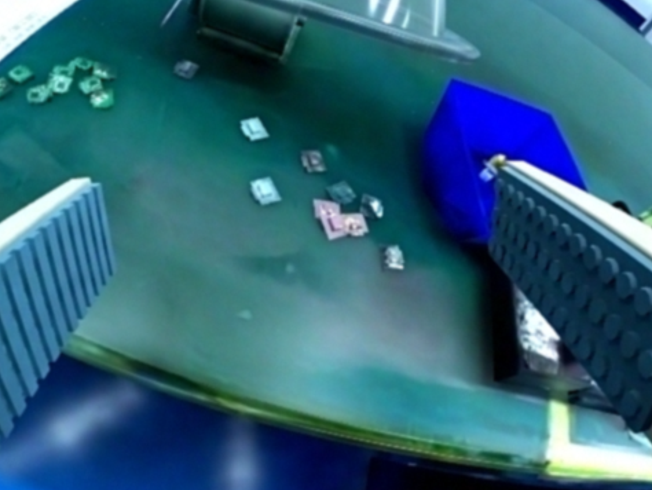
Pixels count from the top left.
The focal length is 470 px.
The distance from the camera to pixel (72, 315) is 6.8cm.
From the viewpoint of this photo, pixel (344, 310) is 25.4cm away.
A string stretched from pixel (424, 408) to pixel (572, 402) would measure 12.3cm.
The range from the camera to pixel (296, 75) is 33.0cm.
